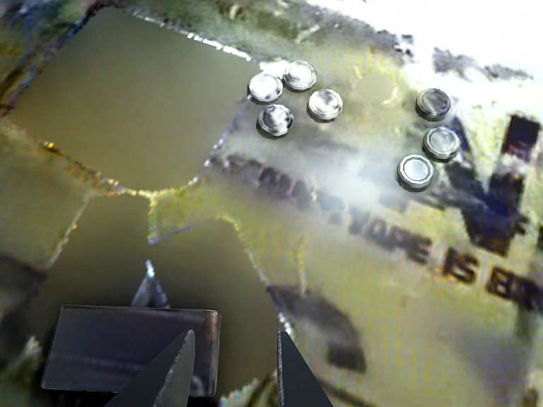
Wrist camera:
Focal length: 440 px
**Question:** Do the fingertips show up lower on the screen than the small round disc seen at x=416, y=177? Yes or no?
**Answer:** Yes

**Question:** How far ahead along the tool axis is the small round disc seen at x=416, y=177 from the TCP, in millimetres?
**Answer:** ~48 millimetres

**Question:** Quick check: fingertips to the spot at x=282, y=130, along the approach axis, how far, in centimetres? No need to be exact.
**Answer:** ~6 centimetres

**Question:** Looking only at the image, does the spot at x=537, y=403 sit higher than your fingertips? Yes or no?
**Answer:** No

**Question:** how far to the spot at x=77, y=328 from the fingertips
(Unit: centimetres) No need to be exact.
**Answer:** ~4 centimetres

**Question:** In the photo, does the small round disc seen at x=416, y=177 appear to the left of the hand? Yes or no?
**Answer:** No

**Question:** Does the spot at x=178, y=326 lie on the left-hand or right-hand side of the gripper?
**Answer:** Left

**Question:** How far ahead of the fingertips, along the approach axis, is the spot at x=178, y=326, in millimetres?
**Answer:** ~18 millimetres

